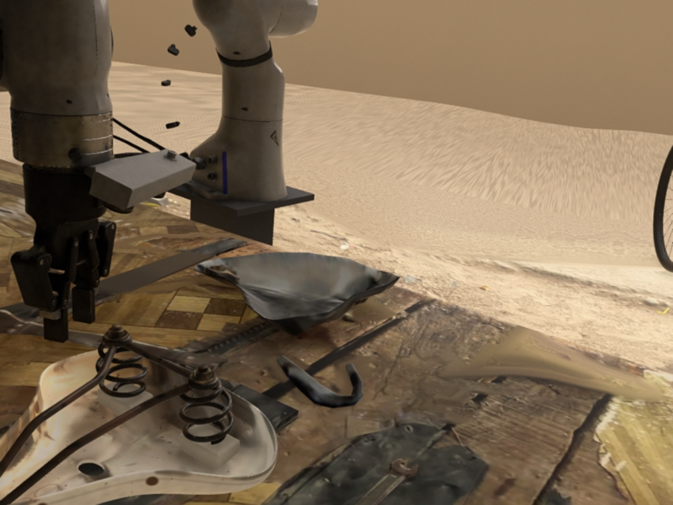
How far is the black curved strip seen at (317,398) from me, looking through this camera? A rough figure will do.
about 64 cm
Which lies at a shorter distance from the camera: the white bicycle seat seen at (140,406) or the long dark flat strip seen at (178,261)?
the white bicycle seat
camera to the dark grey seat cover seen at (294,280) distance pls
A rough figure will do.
about 89 cm
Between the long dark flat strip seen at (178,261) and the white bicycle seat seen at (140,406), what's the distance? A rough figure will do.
about 47 cm
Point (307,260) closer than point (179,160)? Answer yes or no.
no
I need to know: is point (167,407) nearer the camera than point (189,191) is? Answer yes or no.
yes
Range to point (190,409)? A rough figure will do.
about 58 cm
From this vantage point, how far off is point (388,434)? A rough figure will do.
about 60 cm
